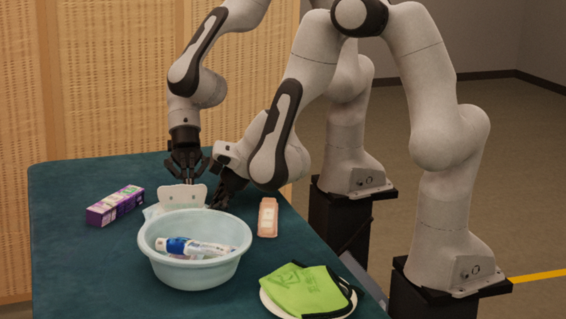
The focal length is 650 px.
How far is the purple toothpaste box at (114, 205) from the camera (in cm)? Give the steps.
True size ≈ 19.0 cm
Edge pixels: (86, 222), (144, 189)
Size in the image = √((144 − 86)² + (222 − 189)²) = 67 px
Depth = focal length × true size ÷ size in the image = 650 × 19.0 ÷ 67 = 184.3 cm
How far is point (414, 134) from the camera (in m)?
1.325
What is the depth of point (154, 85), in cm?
256.8
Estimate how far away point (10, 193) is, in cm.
243.4
